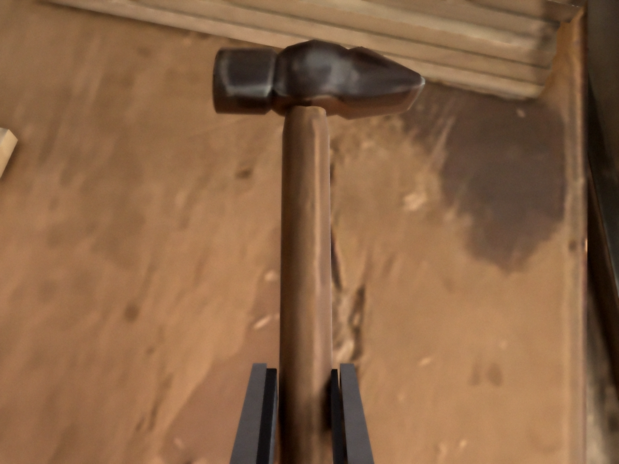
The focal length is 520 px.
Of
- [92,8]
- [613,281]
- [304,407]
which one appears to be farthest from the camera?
[613,281]

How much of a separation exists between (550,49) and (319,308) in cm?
19.3

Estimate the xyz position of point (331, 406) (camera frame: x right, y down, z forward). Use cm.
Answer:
(0.6, 5.0, 14.8)

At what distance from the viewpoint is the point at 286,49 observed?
0.162m

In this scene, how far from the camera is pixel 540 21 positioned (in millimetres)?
249

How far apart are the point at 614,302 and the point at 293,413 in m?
0.315

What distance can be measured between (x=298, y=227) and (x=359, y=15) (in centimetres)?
15.0

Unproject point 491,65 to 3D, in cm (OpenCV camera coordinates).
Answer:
(9.4, -8.6, 26.9)

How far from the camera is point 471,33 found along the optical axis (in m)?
0.256

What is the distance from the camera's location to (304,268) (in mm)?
151

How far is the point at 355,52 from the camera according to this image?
6.34 inches

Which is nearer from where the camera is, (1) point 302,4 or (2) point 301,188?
(2) point 301,188

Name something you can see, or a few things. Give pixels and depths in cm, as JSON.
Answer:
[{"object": "hammer", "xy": [311, 96], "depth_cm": 15.9}]

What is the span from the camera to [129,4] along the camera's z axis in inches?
10.76

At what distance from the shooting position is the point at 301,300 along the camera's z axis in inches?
5.90

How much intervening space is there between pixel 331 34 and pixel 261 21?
3.7 cm

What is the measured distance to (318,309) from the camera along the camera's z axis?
150 mm

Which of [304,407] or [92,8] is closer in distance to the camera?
[304,407]
